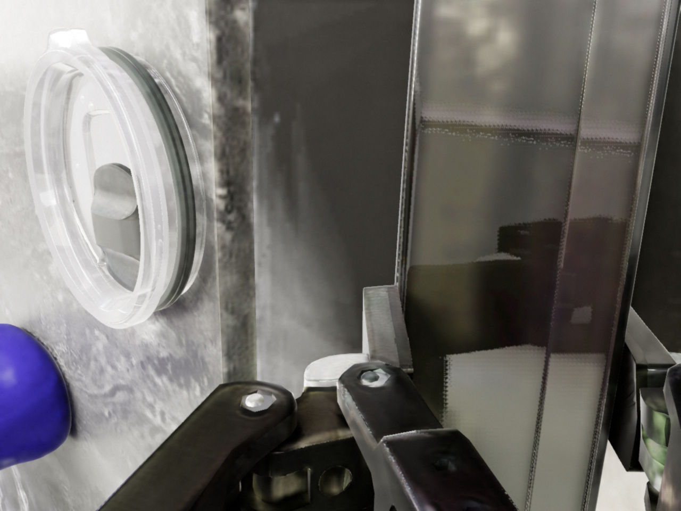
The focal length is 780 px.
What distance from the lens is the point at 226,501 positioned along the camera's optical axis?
12.8cm

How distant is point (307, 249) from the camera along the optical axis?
246mm

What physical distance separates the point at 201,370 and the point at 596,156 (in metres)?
0.152

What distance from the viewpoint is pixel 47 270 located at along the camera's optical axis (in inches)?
13.43

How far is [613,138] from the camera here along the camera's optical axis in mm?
138

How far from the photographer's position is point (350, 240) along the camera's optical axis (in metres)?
0.253

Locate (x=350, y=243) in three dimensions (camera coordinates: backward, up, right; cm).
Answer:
(-25.3, 0.4, 0.3)

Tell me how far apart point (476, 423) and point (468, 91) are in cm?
7.1

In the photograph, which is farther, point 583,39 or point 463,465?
point 583,39

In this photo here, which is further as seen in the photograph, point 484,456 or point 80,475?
point 80,475

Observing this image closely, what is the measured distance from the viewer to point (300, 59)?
0.223m

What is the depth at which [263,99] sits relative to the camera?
0.726 ft

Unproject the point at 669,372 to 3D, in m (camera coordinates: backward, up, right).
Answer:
(-0.127, -0.019, 0.053)

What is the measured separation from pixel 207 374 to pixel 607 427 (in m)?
0.139

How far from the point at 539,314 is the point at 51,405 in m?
0.259

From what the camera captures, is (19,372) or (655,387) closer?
(655,387)

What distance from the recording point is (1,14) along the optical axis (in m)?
0.314
